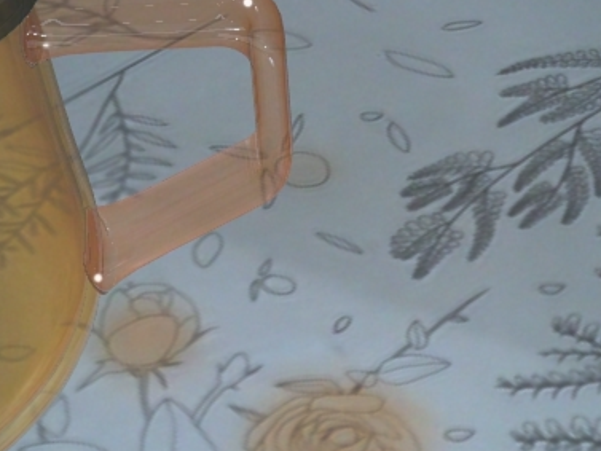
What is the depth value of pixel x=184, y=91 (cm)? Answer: 63.9 cm
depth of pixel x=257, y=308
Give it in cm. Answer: 60.1 cm
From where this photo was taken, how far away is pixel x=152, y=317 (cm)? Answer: 59.8 cm
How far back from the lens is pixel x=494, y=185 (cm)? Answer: 62.6 cm
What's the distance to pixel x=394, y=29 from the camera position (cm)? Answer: 65.4 cm
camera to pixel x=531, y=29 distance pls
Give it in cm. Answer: 65.7 cm
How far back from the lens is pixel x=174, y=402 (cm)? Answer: 58.5 cm
